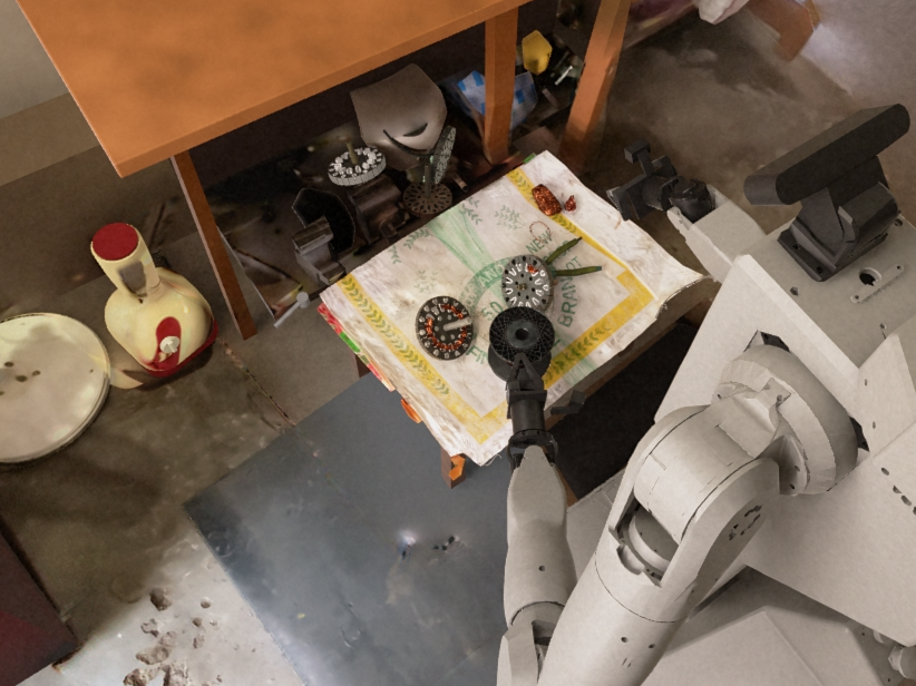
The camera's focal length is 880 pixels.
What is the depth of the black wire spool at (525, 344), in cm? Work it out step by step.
True size ~ 11.6 cm
Edge pixels: (490, 344), (553, 344)
Size in pixels = 553 - 490 = 63 px
Depth = focal length * true size / size in pixels = 880 * 11.6 / 63 = 162.0 cm
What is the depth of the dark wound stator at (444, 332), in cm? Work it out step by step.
True size ~ 12.4 cm
Edge pixels: (437, 296), (450, 360)
Size in pixels = sqrt((450 - 437)**2 + (360 - 296)**2) = 65 px
Depth = focal length * true size / size in pixels = 880 * 12.4 / 65 = 167.9 cm
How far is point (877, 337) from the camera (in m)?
0.816
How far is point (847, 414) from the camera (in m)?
0.833
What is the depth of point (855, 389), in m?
0.798
